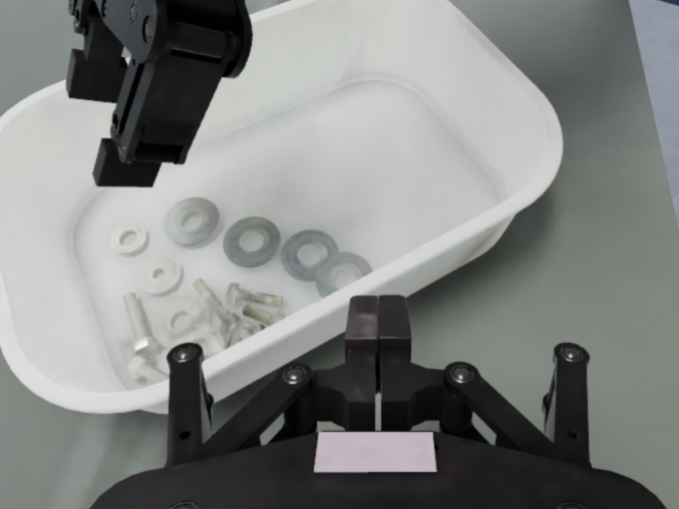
Prompt: Side offset from my fingertips to the small washer at <177, 303> (metres)?
Response: 0.096 m to the left.

Prompt: Aligning with the bolt at <140, 362>. Lateral correction? Vertical correction (metres)?
Response: 0.104 m to the left and 0.071 m down.

Prompt: Tell me whether the jaws would still fall short of the small washer at <177, 303> once pushed 0.05 m along their axis. Answer yes or no.
Response: Yes.

Prompt: What lateral correction lines the TCP up with the large washer at <248, 259> (metres)?
Response: 0.065 m to the left.

Prompt: what move, relative to the hand itself, reaches the point at <158, 79>
Measure in metres.
Response: 0.057 m to the left, 0.058 m up and 0.025 m forward.

Prompt: Is the point at <10, 333> found on the right side of the jaws from the camera's view? Answer yes or no.
Response: No.

Prompt: Would a 0.06 m advance of the TCP along its approach vector fall short of the large washer at <248, 259>? Answer yes or no.
Response: Yes.

Prompt: Given the gripper's current pointing direction, how far ahead of the fingertips is the bolt at <140, 362> (metres)?
Response: Roughly 0.056 m.

